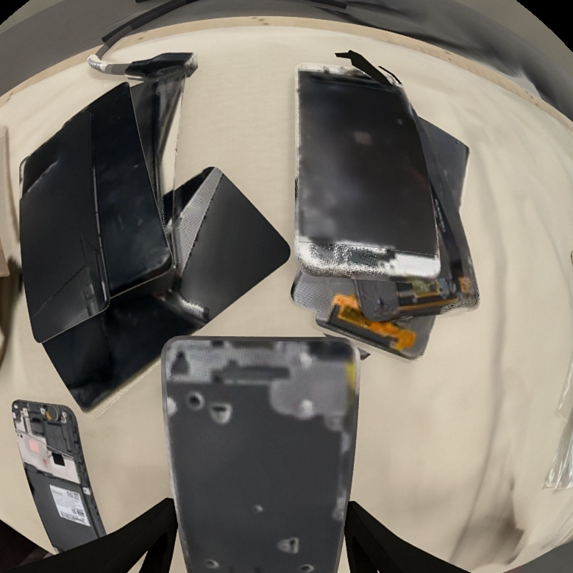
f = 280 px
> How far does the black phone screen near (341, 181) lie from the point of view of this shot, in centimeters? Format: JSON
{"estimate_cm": 13.5}
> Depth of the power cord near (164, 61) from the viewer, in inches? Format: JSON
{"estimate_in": 5.8}
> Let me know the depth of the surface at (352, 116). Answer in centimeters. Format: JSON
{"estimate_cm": 14.3}
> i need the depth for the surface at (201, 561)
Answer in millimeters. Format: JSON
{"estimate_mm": 74}
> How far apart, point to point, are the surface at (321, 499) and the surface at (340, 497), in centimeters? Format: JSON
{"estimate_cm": 0.8}
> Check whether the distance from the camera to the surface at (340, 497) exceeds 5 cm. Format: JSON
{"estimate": true}
